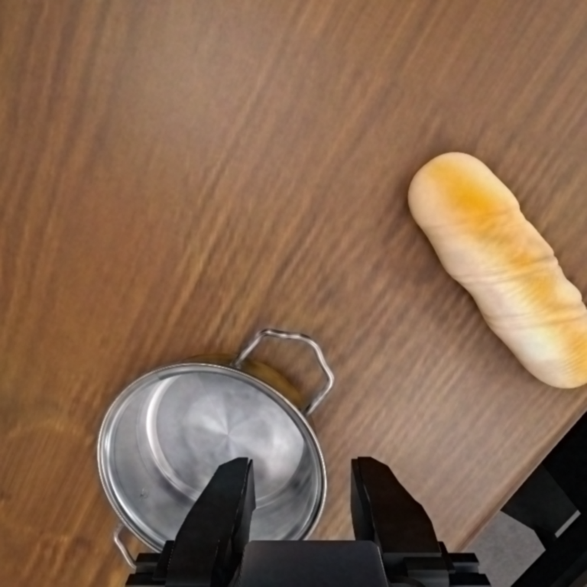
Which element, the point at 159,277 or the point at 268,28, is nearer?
the point at 268,28

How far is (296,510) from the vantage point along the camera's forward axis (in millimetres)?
172

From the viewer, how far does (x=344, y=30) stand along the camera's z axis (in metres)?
0.14

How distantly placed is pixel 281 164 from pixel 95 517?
21.4 cm

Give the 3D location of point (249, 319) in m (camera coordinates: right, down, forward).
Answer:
(-0.020, 0.012, 0.174)

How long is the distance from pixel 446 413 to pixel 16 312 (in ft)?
0.70

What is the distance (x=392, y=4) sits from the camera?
0.462ft

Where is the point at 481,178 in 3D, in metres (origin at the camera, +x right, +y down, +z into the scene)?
(0.065, -0.040, 0.130)

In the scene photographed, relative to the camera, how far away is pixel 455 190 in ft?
0.43

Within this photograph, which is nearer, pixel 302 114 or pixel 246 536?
pixel 246 536

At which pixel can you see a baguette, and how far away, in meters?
(480, 225), 0.128 meters

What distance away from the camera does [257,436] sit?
0.604 ft

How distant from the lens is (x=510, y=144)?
145 millimetres

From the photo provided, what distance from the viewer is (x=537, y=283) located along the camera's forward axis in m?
0.13

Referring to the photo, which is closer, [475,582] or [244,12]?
[475,582]

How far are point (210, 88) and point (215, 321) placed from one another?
10.0 cm

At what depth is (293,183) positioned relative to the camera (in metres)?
0.16

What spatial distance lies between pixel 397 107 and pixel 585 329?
0.11 metres
